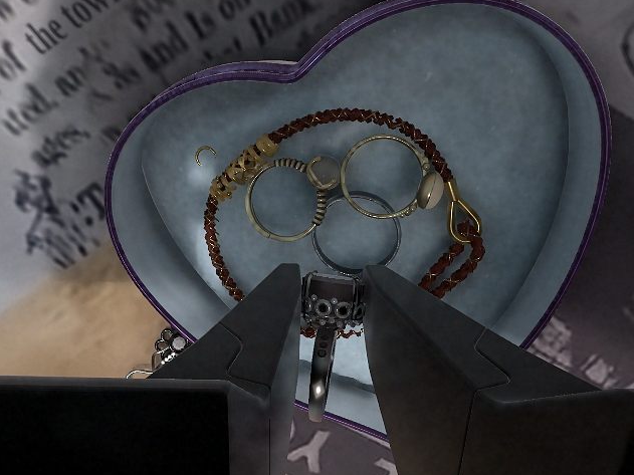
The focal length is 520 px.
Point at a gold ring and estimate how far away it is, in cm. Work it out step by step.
Pixel: (423, 196)
Edges: (342, 192), (428, 162)
Size in the image = √((428 - 342)² + (192 - 162)²) = 91 px
Real size ≈ 2.0 cm
Depth = focal length · real size / size in the image = 520 · 2.0 / 91 = 11.4 cm
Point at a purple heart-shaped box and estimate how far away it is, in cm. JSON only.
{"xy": [202, 304], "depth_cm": 14.2}
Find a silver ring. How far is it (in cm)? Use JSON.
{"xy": [325, 301], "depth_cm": 10.1}
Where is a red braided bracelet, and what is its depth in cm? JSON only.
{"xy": [470, 237], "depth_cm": 11.8}
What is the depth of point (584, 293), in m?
0.139
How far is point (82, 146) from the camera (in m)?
0.144
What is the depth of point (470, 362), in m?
0.065
